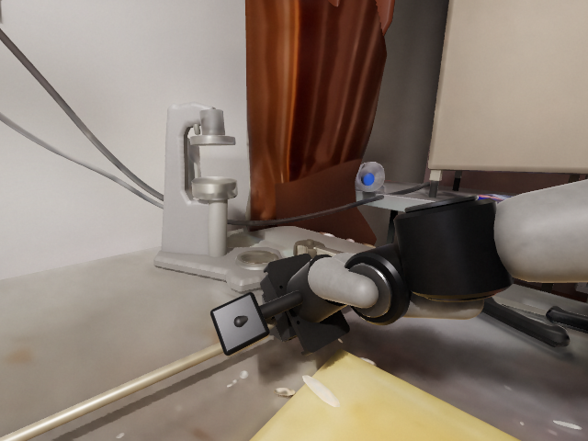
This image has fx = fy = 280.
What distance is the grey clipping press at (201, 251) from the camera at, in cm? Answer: 64.9
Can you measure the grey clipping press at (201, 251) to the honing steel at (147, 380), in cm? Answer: 39.1
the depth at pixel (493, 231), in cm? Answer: 16.8
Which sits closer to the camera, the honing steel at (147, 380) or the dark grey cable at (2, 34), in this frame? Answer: honing steel
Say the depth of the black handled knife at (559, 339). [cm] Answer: 43.7
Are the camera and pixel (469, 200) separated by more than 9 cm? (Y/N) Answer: Y
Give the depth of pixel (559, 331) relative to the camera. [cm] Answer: 45.1
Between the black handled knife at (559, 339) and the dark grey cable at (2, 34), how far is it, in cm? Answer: 109.9
